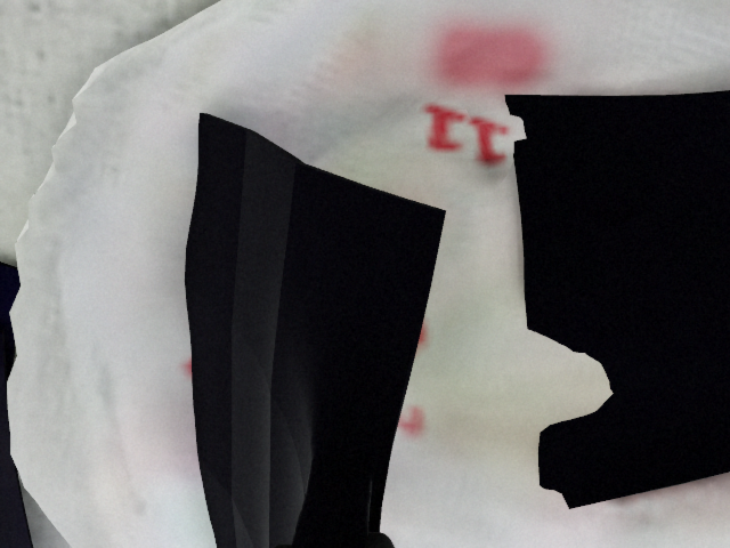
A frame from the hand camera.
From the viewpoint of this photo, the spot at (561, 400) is 0.213m away.
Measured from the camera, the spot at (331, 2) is 0.178m away.
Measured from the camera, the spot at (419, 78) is 0.189m away.
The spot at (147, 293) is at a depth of 0.197m.
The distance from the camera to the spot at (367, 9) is 0.178m.
